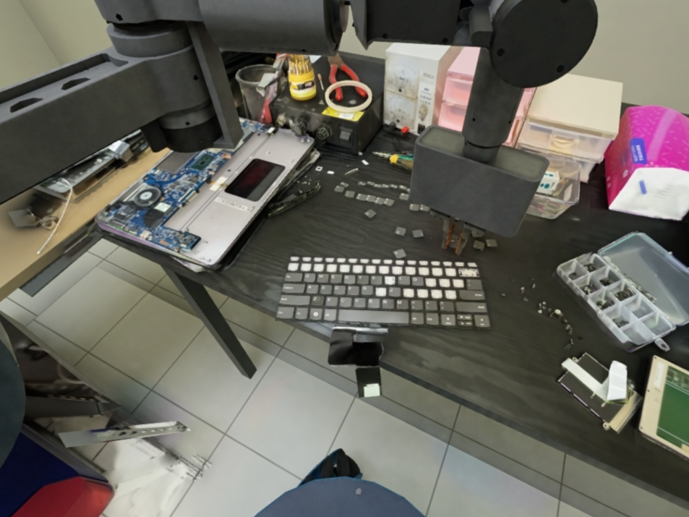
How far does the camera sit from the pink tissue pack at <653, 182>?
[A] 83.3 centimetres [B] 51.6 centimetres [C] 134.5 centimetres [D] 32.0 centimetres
[B]
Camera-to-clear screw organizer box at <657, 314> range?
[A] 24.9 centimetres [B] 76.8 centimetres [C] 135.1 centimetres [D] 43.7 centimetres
[D]
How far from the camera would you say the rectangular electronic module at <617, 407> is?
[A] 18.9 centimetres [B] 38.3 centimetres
[B]
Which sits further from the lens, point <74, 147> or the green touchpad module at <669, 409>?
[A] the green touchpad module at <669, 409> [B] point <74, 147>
[A]
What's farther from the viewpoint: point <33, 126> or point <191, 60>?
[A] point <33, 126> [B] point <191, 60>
[B]
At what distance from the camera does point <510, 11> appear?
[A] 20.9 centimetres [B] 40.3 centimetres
[A]
